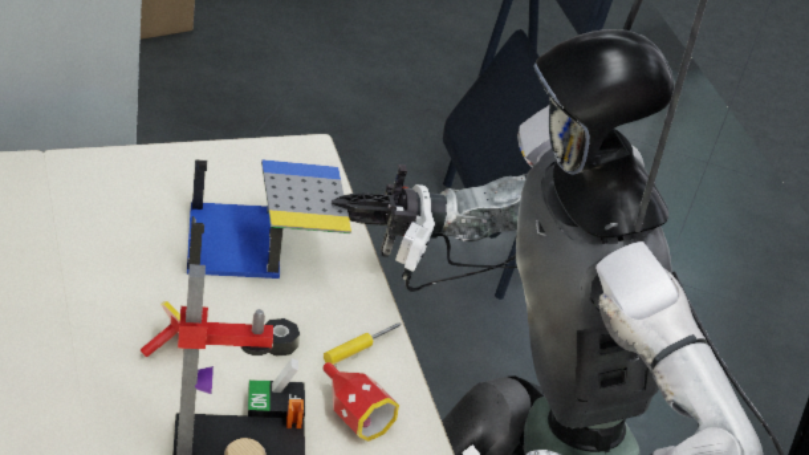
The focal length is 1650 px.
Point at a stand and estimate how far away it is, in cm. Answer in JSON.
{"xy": [275, 414], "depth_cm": 186.2}
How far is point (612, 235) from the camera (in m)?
1.740
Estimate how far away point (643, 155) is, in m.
3.837
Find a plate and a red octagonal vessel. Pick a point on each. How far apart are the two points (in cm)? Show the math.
Plate: at (308, 204), depth ≈ 204.4 cm
Red octagonal vessel: at (374, 405), depth ≈ 184.1 cm
Gap across the image ≈ 23.3 cm
Depth gap = 204.4 − 184.1 = 20.3 cm
Distance = √(gap across the image² + depth gap²) = √(23.3² + 20.3²) = 30.9 cm
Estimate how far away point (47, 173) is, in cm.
219.4
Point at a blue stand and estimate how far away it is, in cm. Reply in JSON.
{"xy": [249, 254], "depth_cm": 210.1}
